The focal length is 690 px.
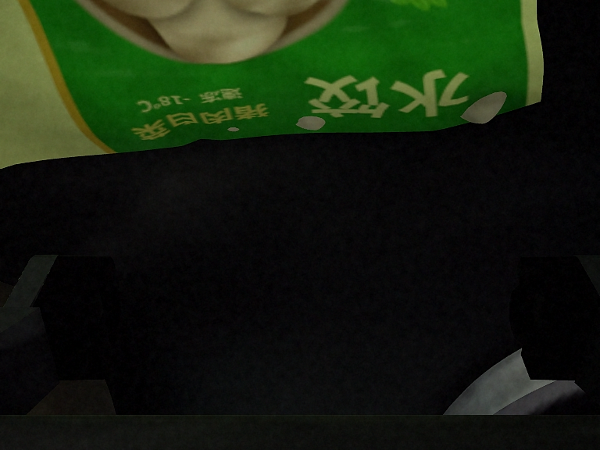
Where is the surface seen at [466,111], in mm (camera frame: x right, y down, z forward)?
(64, -44, 268)

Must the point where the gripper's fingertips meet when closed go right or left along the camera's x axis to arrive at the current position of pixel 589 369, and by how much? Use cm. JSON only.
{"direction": "right", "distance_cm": 4.8}

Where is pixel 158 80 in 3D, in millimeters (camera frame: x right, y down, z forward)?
(-49, -50, 240)

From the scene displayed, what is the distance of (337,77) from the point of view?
23.8 centimetres

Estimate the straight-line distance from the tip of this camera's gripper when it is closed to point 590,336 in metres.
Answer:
0.051

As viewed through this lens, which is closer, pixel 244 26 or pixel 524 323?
pixel 524 323

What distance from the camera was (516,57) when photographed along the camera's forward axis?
0.243 metres

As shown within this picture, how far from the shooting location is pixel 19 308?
4.62 inches

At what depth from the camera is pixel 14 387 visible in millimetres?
118

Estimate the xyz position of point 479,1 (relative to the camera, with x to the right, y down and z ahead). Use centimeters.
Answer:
(5.8, -7.2, 22.5)

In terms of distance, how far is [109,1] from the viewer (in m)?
0.222

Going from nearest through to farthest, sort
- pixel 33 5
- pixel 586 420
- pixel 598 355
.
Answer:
pixel 586 420
pixel 598 355
pixel 33 5

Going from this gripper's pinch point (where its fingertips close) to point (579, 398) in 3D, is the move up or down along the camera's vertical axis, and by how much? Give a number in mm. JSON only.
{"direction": "down", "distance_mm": 69}

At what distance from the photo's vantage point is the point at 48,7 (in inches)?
8.72

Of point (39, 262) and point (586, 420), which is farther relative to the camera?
point (39, 262)

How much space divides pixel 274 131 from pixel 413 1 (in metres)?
0.086

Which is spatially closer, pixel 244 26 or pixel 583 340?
pixel 583 340

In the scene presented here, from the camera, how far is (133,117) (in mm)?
248

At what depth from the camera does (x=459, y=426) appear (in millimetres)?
86

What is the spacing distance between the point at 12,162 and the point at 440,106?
7.16 inches

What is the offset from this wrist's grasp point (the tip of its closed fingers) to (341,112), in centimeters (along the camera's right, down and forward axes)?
(1.2, -5.3, 12.3)

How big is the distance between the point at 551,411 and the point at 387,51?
7.53 inches

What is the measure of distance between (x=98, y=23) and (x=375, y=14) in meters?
0.089

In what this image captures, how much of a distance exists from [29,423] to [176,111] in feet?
0.592

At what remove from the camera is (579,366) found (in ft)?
0.412

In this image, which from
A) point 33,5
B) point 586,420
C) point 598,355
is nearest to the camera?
point 586,420

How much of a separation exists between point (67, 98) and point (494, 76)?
150 mm
